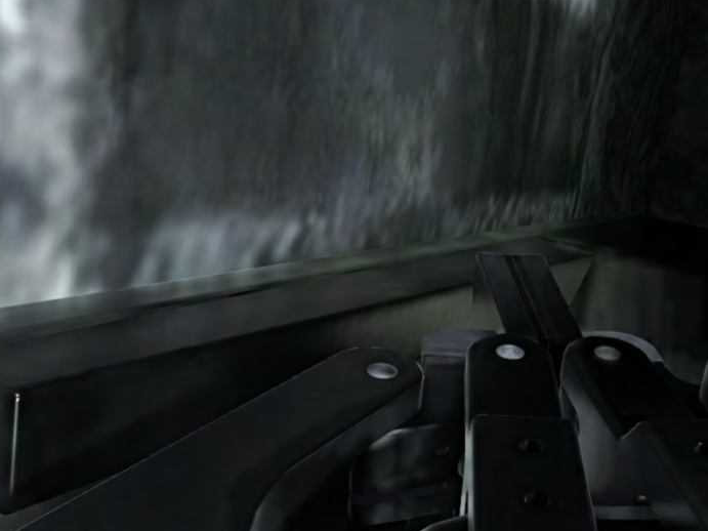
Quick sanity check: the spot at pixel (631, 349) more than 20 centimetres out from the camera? No.
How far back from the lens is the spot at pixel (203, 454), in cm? 10.1
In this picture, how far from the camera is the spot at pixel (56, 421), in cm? 11.4
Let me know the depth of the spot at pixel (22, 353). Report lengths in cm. 12.0
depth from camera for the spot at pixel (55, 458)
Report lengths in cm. 11.5
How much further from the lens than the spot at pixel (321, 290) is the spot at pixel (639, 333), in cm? 10.0
